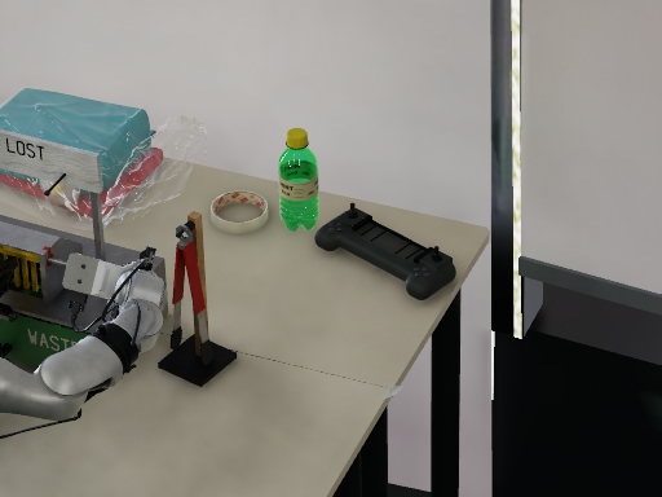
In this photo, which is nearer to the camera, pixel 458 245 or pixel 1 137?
pixel 1 137

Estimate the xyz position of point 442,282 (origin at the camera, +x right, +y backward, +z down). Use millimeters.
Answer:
(159, -3813, 49)

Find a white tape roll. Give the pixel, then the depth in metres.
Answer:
(246, 198), 4.010 metres

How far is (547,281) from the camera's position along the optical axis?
13.966ft

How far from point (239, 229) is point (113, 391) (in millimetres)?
400

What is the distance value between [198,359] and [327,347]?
0.596 feet

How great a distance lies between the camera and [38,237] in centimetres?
363.9

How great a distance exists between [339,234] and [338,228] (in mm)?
12

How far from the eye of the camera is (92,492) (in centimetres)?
348.9

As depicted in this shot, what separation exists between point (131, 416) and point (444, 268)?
20.26 inches

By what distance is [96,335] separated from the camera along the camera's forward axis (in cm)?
332.6

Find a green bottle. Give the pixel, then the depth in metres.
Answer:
[305,171], 3.880 metres

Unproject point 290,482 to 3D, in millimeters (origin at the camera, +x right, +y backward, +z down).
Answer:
(-53, -3498, 304)

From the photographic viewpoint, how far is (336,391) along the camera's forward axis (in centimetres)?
364.8

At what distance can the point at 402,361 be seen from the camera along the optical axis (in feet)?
12.133

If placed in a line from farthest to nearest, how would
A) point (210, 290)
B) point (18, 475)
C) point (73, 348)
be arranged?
point (210, 290)
point (18, 475)
point (73, 348)

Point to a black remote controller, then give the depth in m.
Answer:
(410, 265), 3.823 m

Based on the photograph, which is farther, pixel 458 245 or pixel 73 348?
pixel 458 245

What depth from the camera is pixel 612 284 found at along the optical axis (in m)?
4.197

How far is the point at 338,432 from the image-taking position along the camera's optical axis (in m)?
3.577
